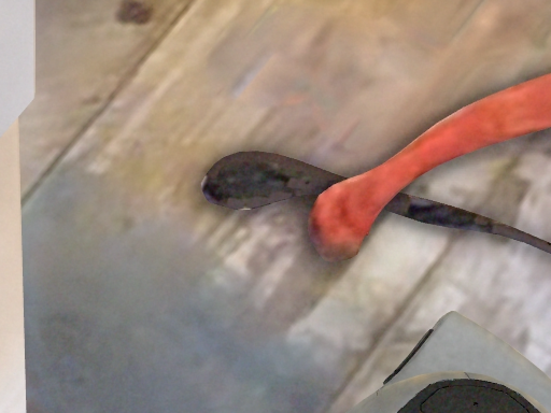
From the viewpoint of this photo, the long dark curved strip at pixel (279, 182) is 92.3 cm away.
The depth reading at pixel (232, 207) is 92.0 cm.
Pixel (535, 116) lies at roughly 94.2 cm from the camera.
